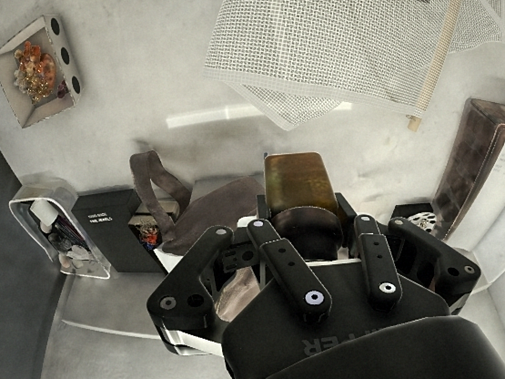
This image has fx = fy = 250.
(1) How far above or below the gripper's pointing line does the brown box at (491,117) sit in the in-hand camera? Give it in inches. Answer in a sentence.
Solution: In the gripper frame, the vertical correction needed to align with the brown box at (491,117) is 3.2 inches up.
(2) Tell me the distance from the camera to the translucent organizer at (39,192). Give it in inches. Answer in a sentence.
Solution: The camera sees the translucent organizer at (39,192) at a depth of 10.9 inches.
(3) The brown box at (491,117): how far in front of the fingers, along the direction the hand points? Give it in inches. Answer in a sentence.
Solution: The forward offset of the brown box at (491,117) from the gripper's fingertips along the tool axis is 2.1 inches.
